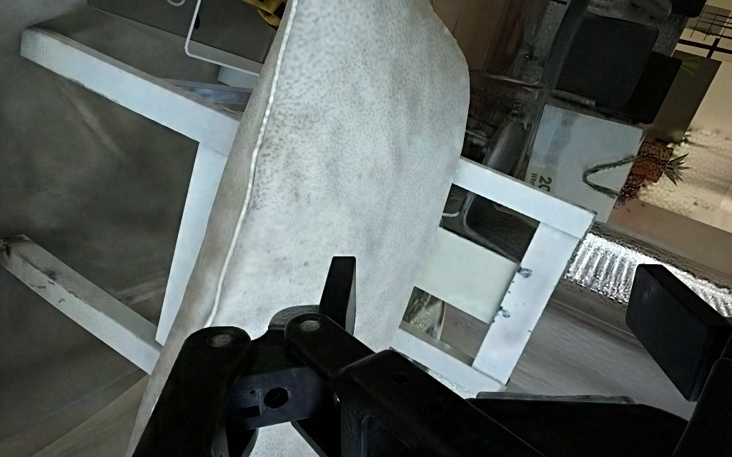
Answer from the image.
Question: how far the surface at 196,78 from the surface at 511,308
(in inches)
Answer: 19.9 inches

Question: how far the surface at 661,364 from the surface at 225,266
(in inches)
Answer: 9.0 inches

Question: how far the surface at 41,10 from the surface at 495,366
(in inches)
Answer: 23.7 inches

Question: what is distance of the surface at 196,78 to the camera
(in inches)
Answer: 26.8 inches

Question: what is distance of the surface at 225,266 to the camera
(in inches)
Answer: 11.7 inches

